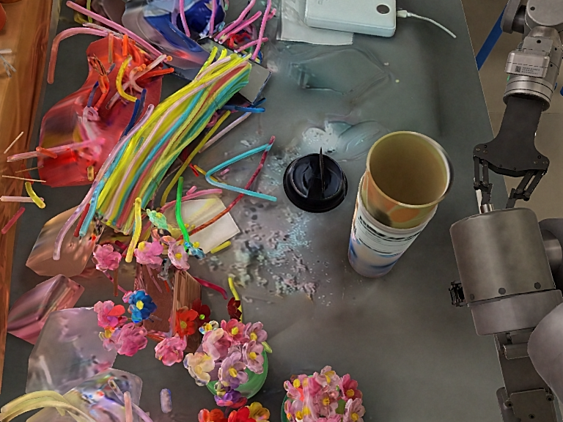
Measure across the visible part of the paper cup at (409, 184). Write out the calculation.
Real size: about 8.3 cm
Opposite edges: (371, 148), (434, 207)
Size in the image = sqrt((434 - 371)^2 + (207 - 148)^2) = 86 px
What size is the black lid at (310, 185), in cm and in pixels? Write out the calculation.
Real size: about 8.3 cm
Opposite edges: (287, 197), (342, 170)
Size in the image = sqrt((342 - 287)^2 + (197 - 170)^2) = 61 px
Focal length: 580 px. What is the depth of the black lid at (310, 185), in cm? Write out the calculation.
Depth = focal length * real size / size in the image = 580 * 8.3 / 61 = 78.9 cm
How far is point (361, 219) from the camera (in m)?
0.616
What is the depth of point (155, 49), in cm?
81.4
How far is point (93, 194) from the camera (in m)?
0.627
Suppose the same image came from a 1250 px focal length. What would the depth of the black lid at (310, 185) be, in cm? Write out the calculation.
Depth = focal length * real size / size in the image = 1250 * 8.3 / 61 = 170.1 cm
